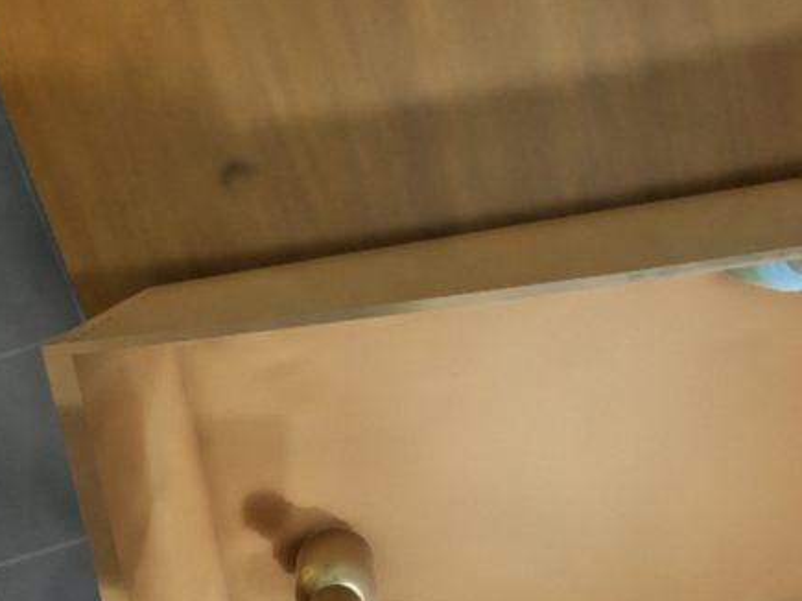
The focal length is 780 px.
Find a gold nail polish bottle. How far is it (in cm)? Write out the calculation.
Location: (323, 546)
Opposite edges: (295, 575), (377, 575)
Size in the image = 377 - 295 = 82 px
True size ≈ 3.0 cm
Depth = focal length * true size / size in the image = 780 * 3.0 / 82 = 28.5 cm
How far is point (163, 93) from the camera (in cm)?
27.5
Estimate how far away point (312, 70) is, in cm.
27.3
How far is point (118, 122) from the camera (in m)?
0.278
